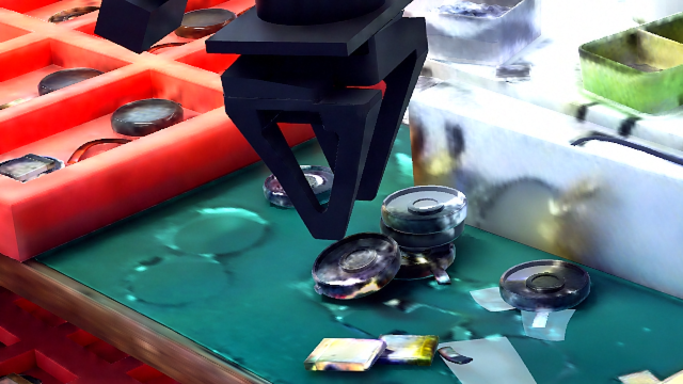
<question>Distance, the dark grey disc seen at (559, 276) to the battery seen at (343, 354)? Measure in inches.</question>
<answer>4.9 in</answer>
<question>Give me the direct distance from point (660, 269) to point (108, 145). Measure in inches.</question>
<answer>14.4 in</answer>
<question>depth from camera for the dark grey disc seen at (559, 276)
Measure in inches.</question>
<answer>38.4 in</answer>
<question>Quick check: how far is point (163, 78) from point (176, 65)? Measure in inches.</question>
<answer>0.5 in</answer>
